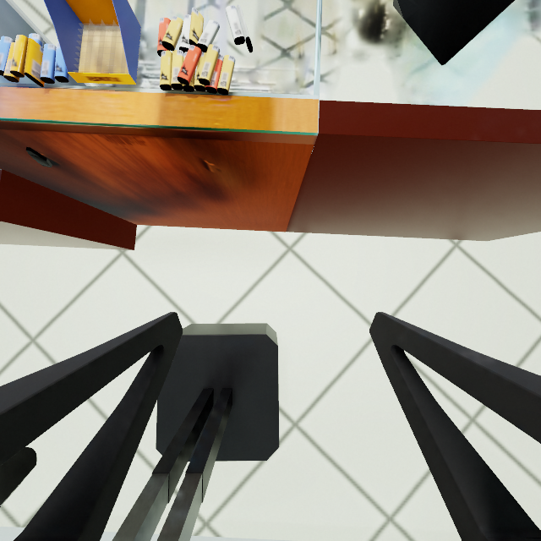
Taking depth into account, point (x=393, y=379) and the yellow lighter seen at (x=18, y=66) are 31.6 in apart.
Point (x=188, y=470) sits 17.9 in from the camera.
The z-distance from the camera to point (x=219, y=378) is 31.6 in.
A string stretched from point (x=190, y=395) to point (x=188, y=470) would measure 15.1 in.
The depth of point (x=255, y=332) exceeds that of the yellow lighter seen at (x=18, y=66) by 19.7 in.
